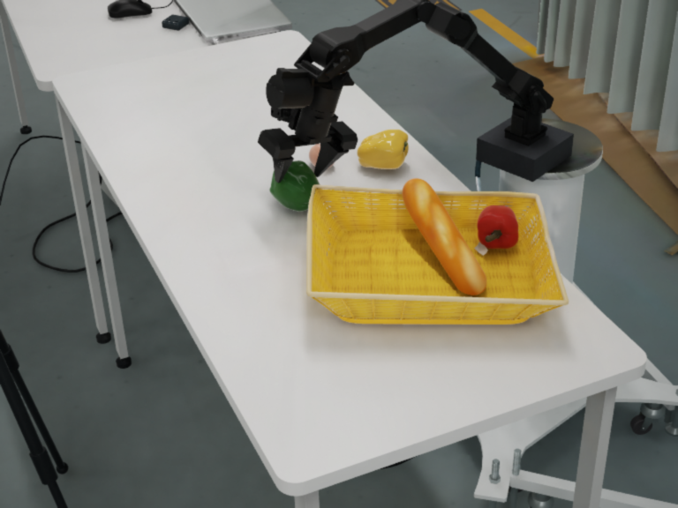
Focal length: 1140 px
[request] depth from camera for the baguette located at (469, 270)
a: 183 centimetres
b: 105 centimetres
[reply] a
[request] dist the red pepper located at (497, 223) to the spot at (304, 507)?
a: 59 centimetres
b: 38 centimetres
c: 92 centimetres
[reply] a
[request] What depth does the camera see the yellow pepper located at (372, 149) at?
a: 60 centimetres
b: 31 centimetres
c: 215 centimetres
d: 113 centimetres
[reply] c
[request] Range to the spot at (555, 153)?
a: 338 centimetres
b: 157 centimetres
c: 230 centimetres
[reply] c
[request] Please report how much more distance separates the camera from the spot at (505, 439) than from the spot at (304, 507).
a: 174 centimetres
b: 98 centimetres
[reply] b
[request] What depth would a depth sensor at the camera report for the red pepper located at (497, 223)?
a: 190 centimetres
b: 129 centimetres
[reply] a
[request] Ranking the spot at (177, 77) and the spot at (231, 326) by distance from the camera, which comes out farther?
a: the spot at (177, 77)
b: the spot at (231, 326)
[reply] a
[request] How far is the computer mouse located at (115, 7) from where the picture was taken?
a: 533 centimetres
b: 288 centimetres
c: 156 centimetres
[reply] b
